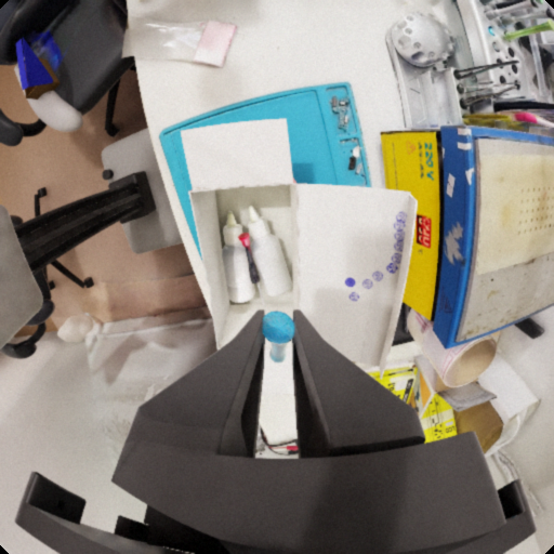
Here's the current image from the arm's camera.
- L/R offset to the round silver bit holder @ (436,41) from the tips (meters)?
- It comes to 0.172 meters right.
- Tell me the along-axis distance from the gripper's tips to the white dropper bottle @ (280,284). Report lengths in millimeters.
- The white dropper bottle @ (280,284): 174 millimeters.
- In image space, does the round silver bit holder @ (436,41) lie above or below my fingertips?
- The round silver bit holder @ (436,41) appears above the fingertips in the photo.
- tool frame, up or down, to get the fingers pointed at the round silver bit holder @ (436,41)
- You'd move up.
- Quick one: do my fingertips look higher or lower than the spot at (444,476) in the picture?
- In the picture, the fingertips appear higher than the spot at (444,476).
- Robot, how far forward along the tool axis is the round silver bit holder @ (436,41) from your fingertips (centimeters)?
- 19.4 centimeters from the fingertips.
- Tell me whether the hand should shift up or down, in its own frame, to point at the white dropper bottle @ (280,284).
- It's down in the gripper's frame.
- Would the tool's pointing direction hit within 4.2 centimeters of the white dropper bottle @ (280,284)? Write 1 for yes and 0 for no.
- 0
